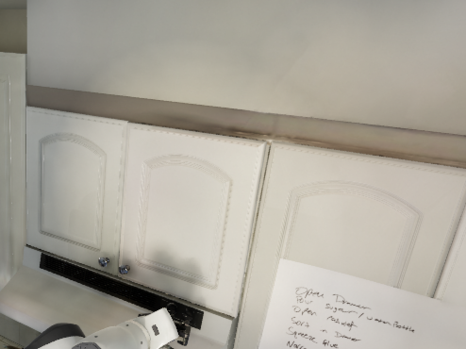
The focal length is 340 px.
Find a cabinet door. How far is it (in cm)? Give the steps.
Pixel: (208, 231)
Edges: (174, 296), (197, 132)
Apparent size = sqrt((197 - 174)^2 + (296 - 132)^2) = 166 px
Real size ≈ 44.2 cm
Depth = focal length * real size / apparent size = 340 * 44.2 / 166 = 90.5 cm
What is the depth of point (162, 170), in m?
0.886
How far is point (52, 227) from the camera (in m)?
1.099
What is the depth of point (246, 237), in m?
0.831
